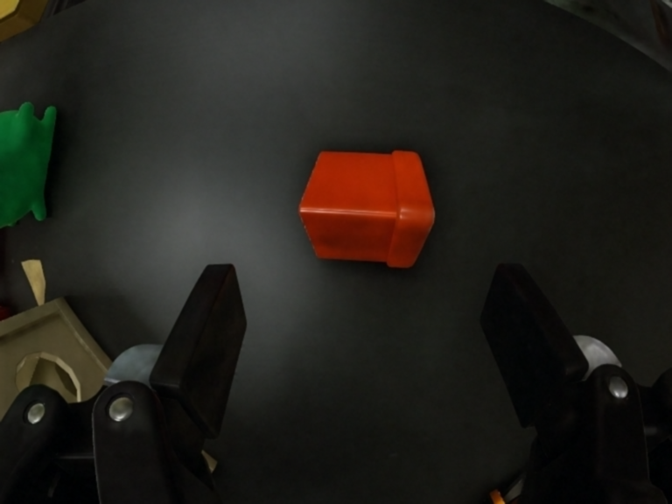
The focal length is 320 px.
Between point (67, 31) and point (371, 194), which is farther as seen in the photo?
point (67, 31)

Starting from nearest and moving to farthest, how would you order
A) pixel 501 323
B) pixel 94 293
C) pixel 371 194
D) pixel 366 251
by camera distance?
pixel 501 323
pixel 371 194
pixel 366 251
pixel 94 293

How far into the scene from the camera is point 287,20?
0.121 m

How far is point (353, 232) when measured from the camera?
10.4 cm

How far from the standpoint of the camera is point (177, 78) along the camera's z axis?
0.413 ft

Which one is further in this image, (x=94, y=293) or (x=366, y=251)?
(x=94, y=293)

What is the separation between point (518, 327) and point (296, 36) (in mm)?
143

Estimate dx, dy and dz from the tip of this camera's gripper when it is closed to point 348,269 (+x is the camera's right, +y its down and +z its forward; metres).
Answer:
(-0.003, 0.000, 0.050)

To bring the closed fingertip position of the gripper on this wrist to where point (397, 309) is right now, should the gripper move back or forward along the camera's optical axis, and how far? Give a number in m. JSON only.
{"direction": "forward", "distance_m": 0.052}

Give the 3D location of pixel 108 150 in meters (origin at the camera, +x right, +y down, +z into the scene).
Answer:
(-0.118, -0.053, 0.131)

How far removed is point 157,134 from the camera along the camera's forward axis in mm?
130

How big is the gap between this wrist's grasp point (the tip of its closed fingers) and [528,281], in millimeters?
43

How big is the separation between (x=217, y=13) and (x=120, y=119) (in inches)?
2.87

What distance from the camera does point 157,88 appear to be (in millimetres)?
127

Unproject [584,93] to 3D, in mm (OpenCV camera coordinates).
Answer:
(133, -85, 120)

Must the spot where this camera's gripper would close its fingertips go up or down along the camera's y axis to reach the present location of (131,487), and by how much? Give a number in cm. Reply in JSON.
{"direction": "down", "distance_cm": 2.2}

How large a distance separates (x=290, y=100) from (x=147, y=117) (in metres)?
0.073

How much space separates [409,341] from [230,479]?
0.142 meters

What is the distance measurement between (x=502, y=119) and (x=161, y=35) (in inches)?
6.90

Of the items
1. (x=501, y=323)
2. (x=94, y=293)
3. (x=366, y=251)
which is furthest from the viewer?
(x=94, y=293)

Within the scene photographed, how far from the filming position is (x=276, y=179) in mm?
132

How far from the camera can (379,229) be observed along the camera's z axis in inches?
3.92

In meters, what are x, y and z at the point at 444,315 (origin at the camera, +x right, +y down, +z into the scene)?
(0.050, 0.029, 0.138)

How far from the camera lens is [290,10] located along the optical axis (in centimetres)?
12.0

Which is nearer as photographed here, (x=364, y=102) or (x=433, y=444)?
(x=364, y=102)

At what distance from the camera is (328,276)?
137 mm

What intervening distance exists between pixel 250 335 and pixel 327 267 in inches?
1.92
